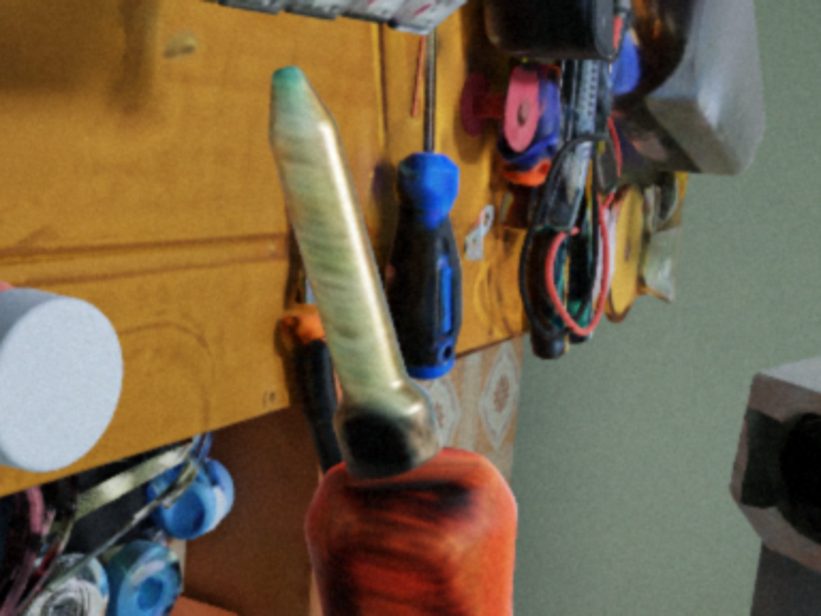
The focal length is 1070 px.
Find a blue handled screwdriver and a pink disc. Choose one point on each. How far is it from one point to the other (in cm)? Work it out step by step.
Blue handled screwdriver: at (435, 326), depth: about 46.9 cm
Pink disc: at (524, 114), depth: about 53.2 cm
Offset across the image: about 11.3 cm
Depth offset = 53.2 - 46.9 = 6.3 cm
Straight-line distance = sqrt(offset across the image^2 + depth offset^2) = sqrt(11.3^2 + 6.3^2) = 12.9 cm
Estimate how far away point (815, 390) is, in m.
0.173
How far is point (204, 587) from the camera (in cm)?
58.4
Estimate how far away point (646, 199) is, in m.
0.815
